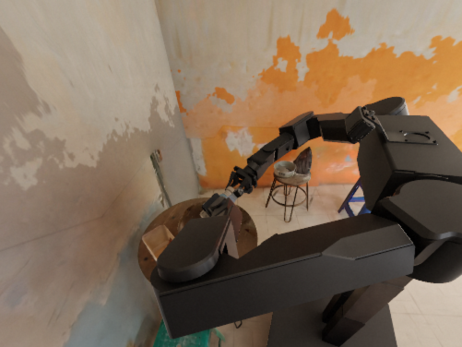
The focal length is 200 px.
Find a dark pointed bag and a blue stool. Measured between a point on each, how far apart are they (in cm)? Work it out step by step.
Dark pointed bag: at (302, 168), depth ≈ 177.8 cm
Blue stool: at (347, 207), depth ≈ 184.5 cm
Gap in the image plane ≈ 56.2 cm
Depth gap = 184.5 − 177.8 = 6.7 cm
Straight-line distance = √(gap in the image plane² + depth gap²) = √(56.2² + 6.7²) = 56.6 cm
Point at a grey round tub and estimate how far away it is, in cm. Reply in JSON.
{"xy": [290, 165], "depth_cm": 186.0}
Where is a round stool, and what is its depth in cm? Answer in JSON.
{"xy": [303, 178], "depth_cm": 175.6}
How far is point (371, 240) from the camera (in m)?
0.256
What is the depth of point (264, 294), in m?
0.239
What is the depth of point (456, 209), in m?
0.260
